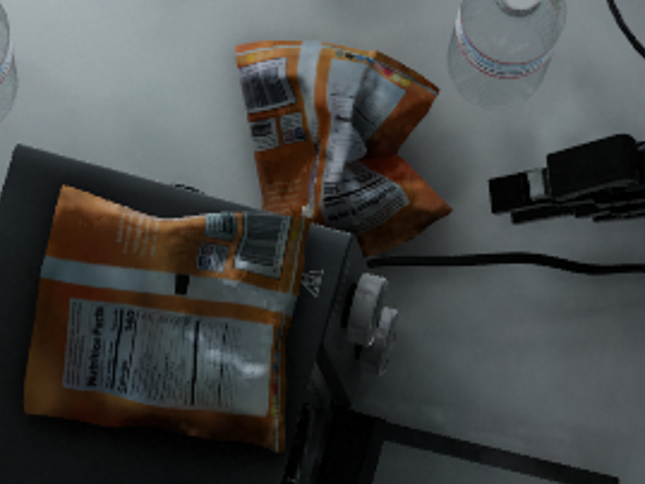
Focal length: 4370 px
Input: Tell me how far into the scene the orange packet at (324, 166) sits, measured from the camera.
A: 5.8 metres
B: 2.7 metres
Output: B: 2.7 metres
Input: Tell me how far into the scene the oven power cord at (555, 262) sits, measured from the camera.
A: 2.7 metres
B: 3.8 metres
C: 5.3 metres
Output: A: 2.7 metres
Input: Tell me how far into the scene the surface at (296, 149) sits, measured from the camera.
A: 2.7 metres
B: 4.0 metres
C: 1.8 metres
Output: A: 2.7 metres
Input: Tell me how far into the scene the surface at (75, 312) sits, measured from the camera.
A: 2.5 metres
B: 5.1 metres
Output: A: 2.5 metres
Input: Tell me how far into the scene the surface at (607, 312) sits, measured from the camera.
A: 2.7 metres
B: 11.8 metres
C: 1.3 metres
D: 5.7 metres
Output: A: 2.7 metres
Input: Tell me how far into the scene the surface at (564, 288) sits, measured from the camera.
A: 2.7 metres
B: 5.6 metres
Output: A: 2.7 metres
